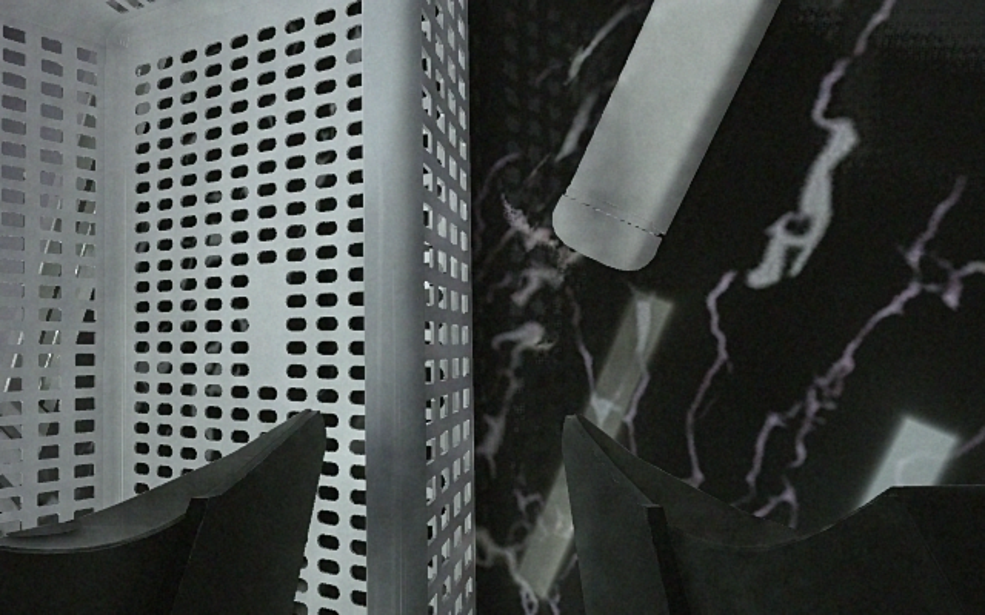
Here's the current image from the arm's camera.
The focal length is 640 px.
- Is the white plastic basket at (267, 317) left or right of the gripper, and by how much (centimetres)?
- About 7.7 centimetres left, I think.
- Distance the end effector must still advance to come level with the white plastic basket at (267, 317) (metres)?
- Approx. 0.100 metres.
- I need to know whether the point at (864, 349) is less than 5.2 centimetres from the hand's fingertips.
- No.
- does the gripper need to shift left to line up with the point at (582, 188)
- No.
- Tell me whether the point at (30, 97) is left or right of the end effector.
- That's left.
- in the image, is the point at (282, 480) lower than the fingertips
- Yes.
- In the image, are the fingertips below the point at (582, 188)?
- Yes.
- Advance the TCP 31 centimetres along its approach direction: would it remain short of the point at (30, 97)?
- No.
